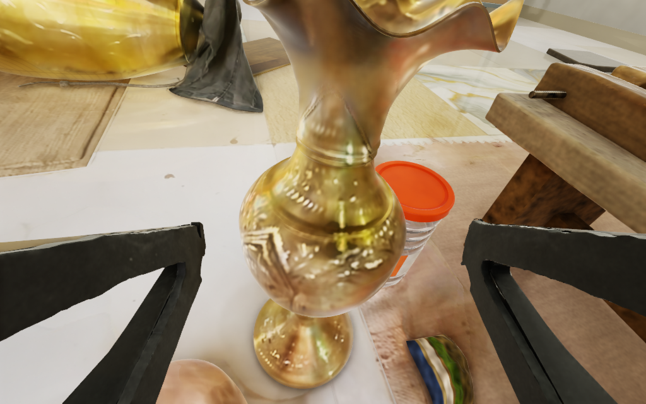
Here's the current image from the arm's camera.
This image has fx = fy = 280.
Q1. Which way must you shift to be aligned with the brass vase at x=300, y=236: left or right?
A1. Left.

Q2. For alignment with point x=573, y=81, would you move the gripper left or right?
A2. Right.

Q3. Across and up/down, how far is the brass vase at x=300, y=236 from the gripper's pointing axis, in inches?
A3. 0.6 in to the left, then 1.2 in down.

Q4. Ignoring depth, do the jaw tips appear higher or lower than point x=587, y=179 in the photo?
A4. Lower.

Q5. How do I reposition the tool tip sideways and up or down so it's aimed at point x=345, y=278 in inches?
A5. 0.4 in to the right, then 2.0 in down.

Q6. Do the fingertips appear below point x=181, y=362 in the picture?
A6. No.

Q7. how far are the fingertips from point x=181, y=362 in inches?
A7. Roughly 9.7 in.

